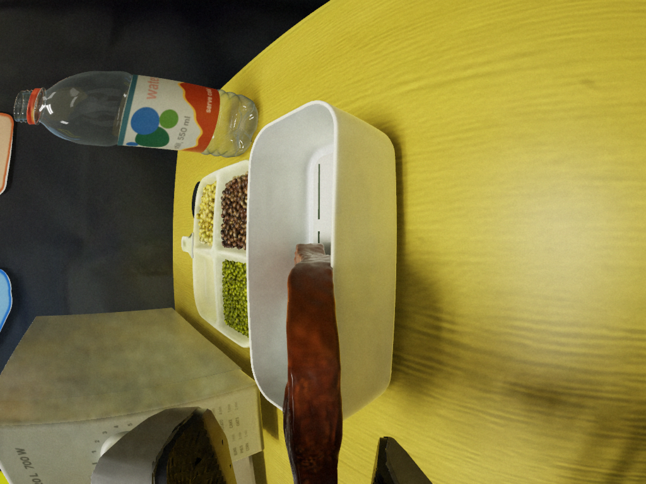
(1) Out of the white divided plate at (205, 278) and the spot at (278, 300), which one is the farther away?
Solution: white divided plate at (205, 278)
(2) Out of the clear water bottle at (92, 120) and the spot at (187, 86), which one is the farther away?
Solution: spot at (187, 86)
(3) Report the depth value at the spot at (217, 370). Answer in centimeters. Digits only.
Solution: 23.6
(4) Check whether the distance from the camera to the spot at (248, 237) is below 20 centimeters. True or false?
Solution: true
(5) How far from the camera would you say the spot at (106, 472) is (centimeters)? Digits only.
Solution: 3.4
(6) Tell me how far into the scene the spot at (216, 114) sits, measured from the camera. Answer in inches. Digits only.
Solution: 8.6
